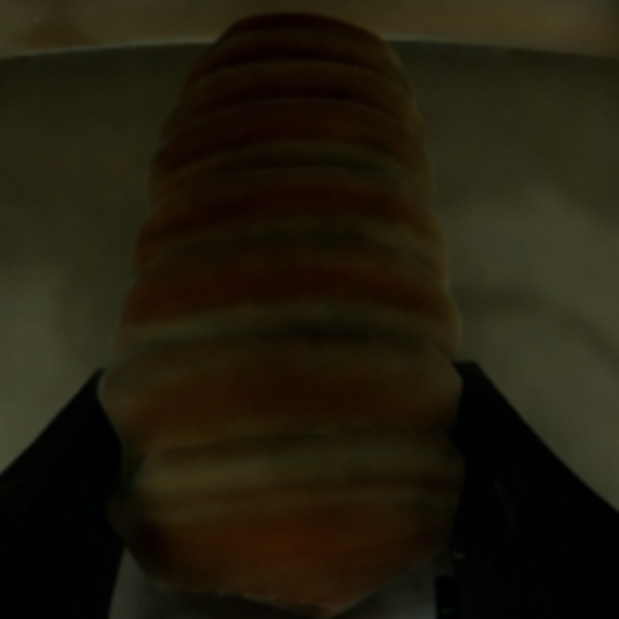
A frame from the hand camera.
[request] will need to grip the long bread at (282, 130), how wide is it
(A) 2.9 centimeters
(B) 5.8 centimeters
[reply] (B)
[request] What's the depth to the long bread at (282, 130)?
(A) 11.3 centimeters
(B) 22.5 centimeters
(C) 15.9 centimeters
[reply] (A)
